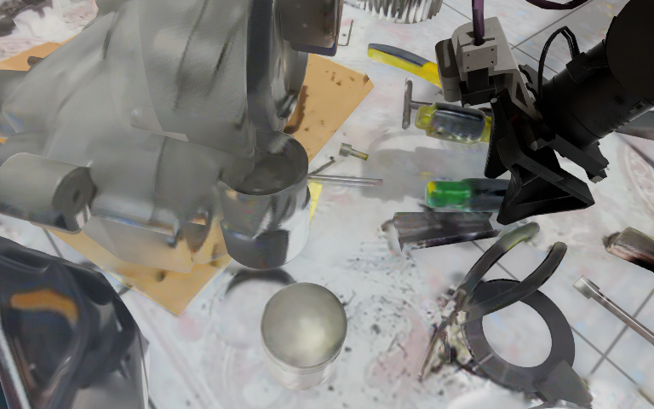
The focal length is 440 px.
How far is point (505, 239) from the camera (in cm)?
39.5
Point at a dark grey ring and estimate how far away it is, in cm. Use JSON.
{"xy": [475, 345], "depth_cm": 34.9}
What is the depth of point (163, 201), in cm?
29.2
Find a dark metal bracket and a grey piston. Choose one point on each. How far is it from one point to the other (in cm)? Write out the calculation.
Dark metal bracket: pixel (404, 223), depth: about 41.1 cm
Grey piston: pixel (309, 326), depth: about 28.5 cm
Gap in the image plane: about 10.5 cm
Depth gap = 41.1 - 28.5 = 12.6 cm
Distance = sqrt(gap in the image plane^2 + depth gap^2) = sqrt(10.5^2 + 12.6^2) = 16.4 cm
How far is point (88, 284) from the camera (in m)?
0.28
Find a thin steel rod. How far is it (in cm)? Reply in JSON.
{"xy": [359, 180], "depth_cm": 43.1}
